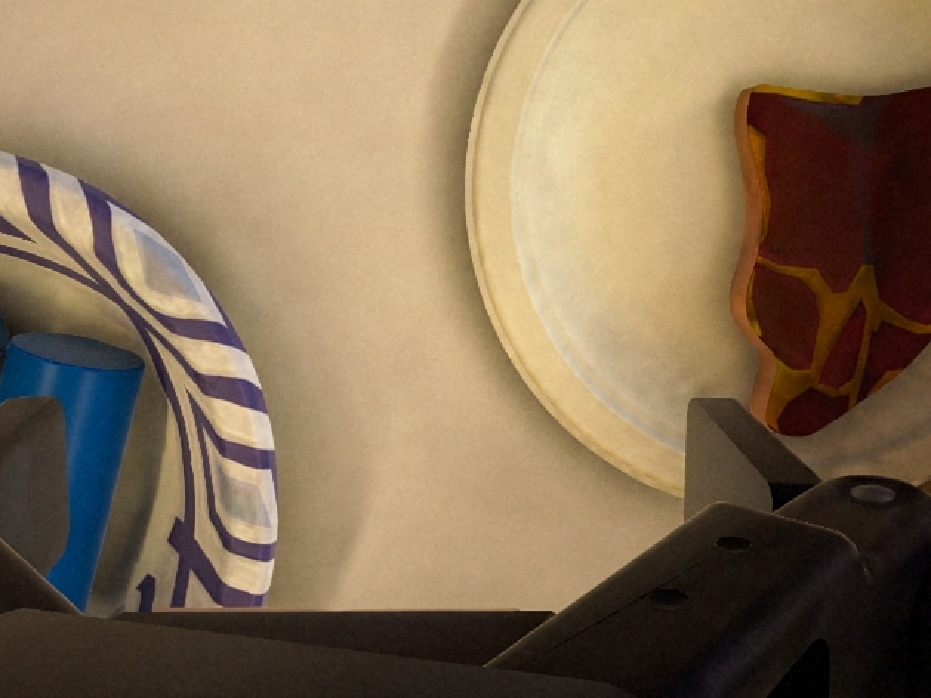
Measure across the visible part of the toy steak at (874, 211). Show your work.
Actual size ≈ 6.9 cm
Opposite edges: (874, 94), (874, 392)
Size in the image = 392 - 94 = 298 px
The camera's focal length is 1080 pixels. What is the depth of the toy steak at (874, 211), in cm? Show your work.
Distance = focal length × actual size / size in the image = 1080 × 6.9 / 298 = 25.0 cm
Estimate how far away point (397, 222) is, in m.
0.257
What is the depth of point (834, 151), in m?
0.250
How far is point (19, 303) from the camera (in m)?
0.249
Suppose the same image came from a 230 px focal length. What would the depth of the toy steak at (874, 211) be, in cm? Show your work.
Distance = focal length × actual size / size in the image = 230 × 6.9 / 298 = 5.3 cm
